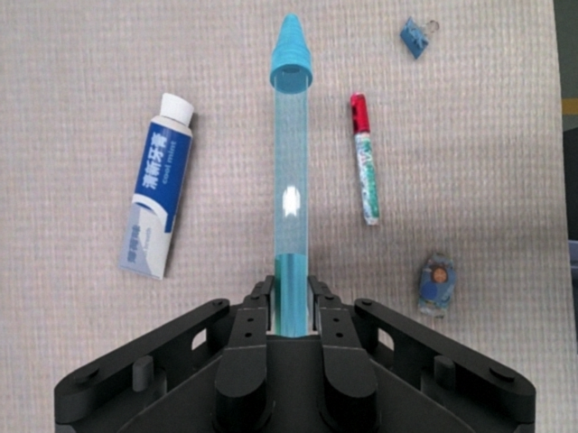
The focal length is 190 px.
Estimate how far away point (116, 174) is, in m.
0.219
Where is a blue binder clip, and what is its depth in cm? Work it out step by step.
Pixel: (410, 33)
Endpoints: (404, 25), (429, 42)
Size in the image = √((429 - 404)² + (42 - 25)²) = 30 px
True size ≈ 3.5 cm
Depth = focal length · true size / size in the image = 190 · 3.5 / 30 = 22.2 cm
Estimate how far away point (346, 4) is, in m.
0.217
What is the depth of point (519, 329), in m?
0.214
